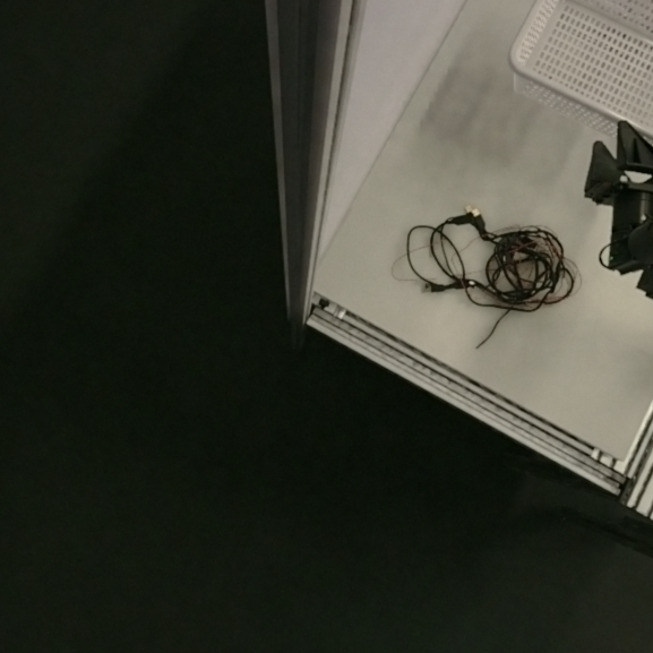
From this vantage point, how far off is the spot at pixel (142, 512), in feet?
5.8 ft
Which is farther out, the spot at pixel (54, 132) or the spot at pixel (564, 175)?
The spot at pixel (54, 132)
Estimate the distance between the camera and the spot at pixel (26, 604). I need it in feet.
5.6 ft
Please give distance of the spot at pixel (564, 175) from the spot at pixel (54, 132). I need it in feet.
5.3 ft
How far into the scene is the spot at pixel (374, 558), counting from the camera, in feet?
5.8 ft
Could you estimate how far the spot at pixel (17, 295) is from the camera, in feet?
6.0 ft
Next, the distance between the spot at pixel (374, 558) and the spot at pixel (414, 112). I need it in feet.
4.4 ft
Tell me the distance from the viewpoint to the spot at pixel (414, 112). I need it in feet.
3.8 ft
